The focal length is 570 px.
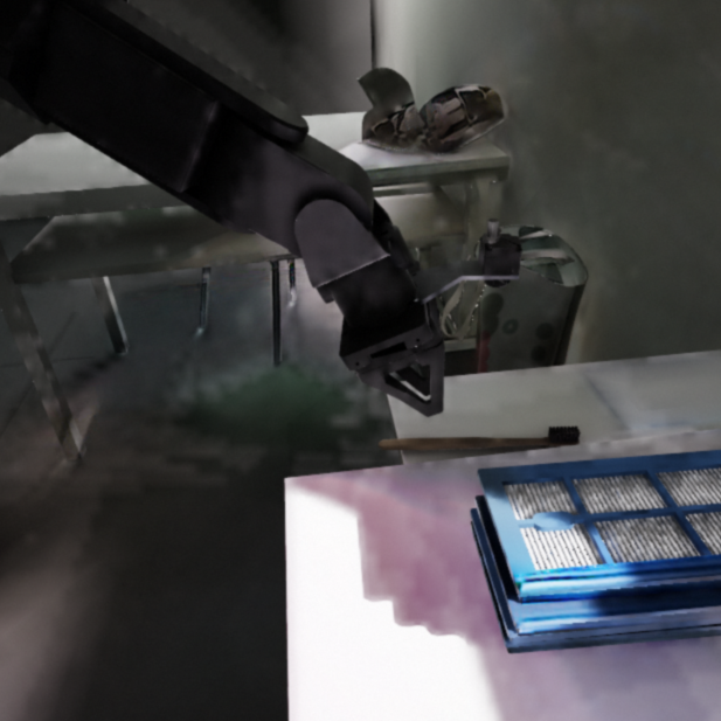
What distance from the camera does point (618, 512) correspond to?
0.323m

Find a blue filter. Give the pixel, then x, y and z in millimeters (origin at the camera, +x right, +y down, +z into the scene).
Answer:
[543,645], at (105, 163, 328)

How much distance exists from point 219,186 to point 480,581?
0.983 ft

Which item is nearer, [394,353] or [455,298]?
[394,353]

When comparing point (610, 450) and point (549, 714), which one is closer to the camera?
point (549, 714)

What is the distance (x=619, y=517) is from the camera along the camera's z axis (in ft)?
1.054

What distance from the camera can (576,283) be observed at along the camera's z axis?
3.034 feet

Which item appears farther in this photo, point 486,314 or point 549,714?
point 486,314

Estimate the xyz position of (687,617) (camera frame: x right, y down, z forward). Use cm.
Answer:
(17.3, 13.6, 30.4)

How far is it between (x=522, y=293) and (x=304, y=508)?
639 millimetres

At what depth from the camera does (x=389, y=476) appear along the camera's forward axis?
1.479ft

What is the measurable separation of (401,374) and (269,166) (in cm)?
20.5

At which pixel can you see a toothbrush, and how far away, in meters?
(559, 434), 0.475 meters

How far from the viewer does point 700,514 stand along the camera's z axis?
325 mm

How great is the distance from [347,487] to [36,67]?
34.3 centimetres

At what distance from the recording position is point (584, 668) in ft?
1.055

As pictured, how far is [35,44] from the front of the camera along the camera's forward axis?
328mm

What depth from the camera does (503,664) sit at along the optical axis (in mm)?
325

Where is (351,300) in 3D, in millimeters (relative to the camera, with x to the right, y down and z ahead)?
(-6, -41, 395)
